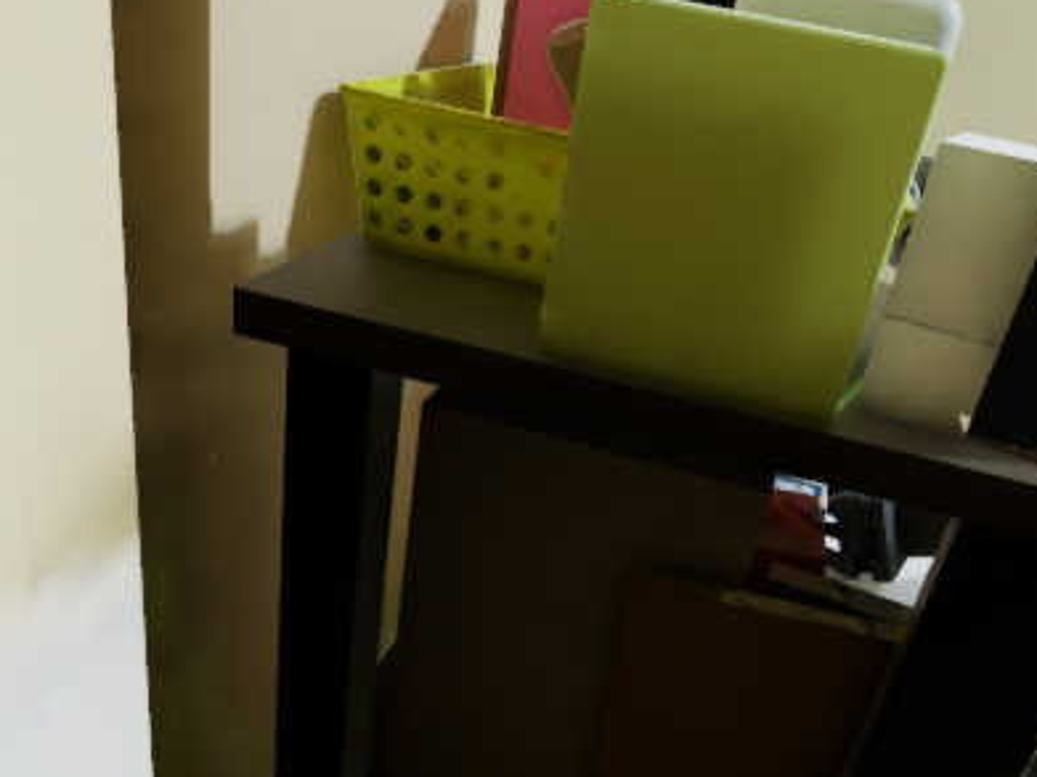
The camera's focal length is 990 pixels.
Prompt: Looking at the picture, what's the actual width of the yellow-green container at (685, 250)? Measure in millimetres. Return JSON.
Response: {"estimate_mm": 119}

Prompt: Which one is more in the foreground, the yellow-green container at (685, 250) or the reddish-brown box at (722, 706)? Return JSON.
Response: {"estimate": "yellow-green container"}

